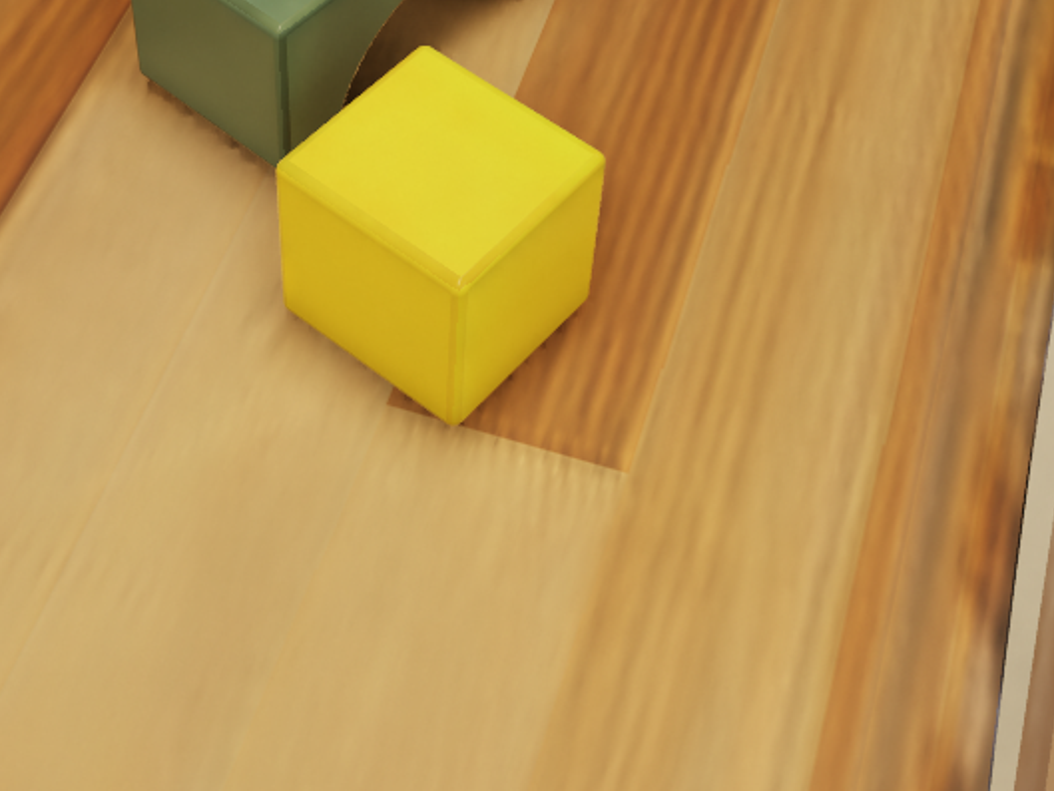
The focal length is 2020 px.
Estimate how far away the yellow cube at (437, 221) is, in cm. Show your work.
Actual size ≈ 3.9 cm
Endpoints: (346, 350), (523, 103)
Apparent size = √((523 − 346)² + (350 − 103)²) = 304 px
Depth = focal length × actual size ÷ apparent size = 2020 × 3.9 ÷ 304 = 25.9 cm
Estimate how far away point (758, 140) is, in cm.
28.7
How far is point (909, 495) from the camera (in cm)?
24.8
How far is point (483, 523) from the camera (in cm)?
24.5
